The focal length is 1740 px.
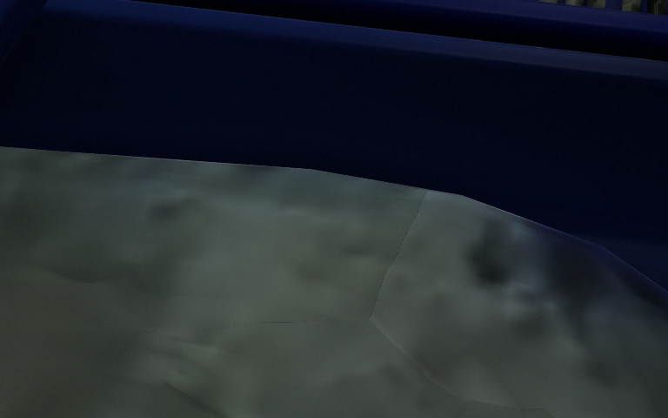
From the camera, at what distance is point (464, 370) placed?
0.362 metres

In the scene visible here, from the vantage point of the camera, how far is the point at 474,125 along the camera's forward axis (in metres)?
0.425

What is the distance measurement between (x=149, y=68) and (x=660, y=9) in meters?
0.145

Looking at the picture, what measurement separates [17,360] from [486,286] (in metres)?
0.102

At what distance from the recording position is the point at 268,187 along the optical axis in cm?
40.9

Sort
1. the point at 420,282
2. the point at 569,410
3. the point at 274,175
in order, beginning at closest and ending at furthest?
the point at 569,410 < the point at 420,282 < the point at 274,175

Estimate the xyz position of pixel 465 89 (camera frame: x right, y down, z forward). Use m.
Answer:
(0.032, -0.029, 0.421)

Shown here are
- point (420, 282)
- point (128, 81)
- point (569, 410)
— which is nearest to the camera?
point (569, 410)

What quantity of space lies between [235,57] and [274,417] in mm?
111

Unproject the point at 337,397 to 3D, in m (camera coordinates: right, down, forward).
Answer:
(0.001, 0.038, 0.355)

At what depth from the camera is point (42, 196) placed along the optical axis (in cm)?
40.0

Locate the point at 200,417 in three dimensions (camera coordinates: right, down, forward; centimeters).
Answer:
(-2.7, 4.2, 35.4)

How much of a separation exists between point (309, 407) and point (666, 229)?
4.59 inches

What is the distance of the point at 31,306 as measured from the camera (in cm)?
37.6

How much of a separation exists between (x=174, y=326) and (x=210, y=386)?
0.067 feet

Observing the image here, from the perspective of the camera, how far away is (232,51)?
1.408ft

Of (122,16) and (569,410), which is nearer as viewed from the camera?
(569,410)

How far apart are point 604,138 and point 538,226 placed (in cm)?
3.5

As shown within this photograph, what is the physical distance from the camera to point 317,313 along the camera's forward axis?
1.227 ft

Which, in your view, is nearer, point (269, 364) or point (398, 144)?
point (269, 364)

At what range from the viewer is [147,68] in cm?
43.6

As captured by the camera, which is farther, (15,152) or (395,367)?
(15,152)

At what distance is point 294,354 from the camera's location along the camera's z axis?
36.6 cm
